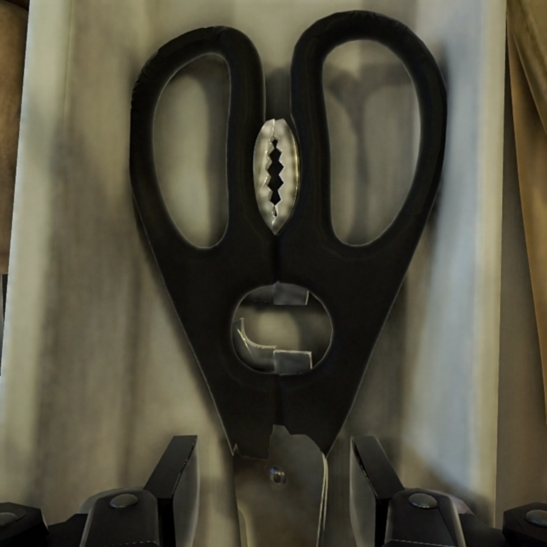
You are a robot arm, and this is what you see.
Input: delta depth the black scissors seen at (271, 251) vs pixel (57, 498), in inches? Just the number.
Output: 0.9
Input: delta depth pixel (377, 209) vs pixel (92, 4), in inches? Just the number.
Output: 1.3
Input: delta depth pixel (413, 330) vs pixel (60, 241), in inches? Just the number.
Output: 1.2
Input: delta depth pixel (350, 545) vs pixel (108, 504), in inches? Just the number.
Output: 2.2
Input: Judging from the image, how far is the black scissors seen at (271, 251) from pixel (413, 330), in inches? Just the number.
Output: 1.7
